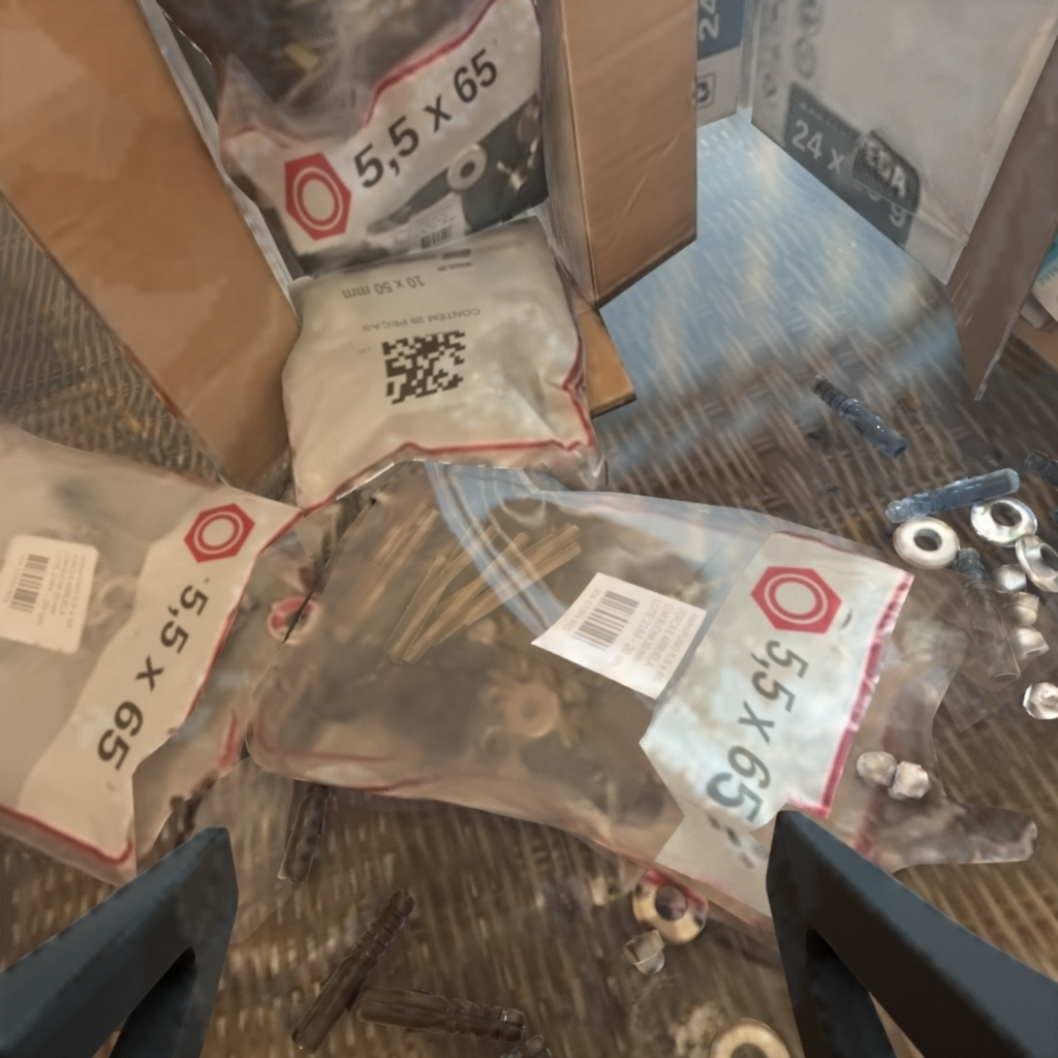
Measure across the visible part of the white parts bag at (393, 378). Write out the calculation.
True size: about 13.5 cm
Opposite edges: (283, 395), (584, 351)
Size in pixels = sqrt((584 - 283)^2 + (395 - 351)^2) = 304 px
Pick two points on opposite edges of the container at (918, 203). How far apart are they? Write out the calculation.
True size: about 6.9 cm
Opposite edges: (860, 145), (957, 242)
Size in pixels = sqrt((957 - 860)^2 + (242 - 145)^2) = 137 px
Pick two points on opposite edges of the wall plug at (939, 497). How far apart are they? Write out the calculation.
True size: about 5.4 cm
Opposite edges: (884, 510), (1018, 480)
Size in pixels = sqrt((1018 - 884)^2 + (510 - 480)^2) = 137 px
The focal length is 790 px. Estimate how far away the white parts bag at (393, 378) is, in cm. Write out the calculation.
Distance = focal length * true size / size in pixels = 790 * 13.5 / 304 = 35.1 cm
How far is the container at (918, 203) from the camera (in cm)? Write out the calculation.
Distance = focal length * true size / size in pixels = 790 * 6.9 / 137 = 39.8 cm
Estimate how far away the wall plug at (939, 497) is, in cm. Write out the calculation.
Distance = focal length * true size / size in pixels = 790 * 5.4 / 137 = 31.1 cm
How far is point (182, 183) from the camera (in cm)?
29.2
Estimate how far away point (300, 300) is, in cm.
37.6
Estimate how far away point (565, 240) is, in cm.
42.3
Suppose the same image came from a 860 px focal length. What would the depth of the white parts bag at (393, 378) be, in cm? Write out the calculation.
Distance = focal length * true size / size in pixels = 860 * 13.5 / 304 = 38.2 cm
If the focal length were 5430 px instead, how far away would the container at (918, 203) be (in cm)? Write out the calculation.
Distance = focal length * true size / size in pixels = 5430 * 6.9 / 137 = 273.5 cm
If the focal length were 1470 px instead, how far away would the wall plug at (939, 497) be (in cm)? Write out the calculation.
Distance = focal length * true size / size in pixels = 1470 * 5.4 / 137 = 57.9 cm
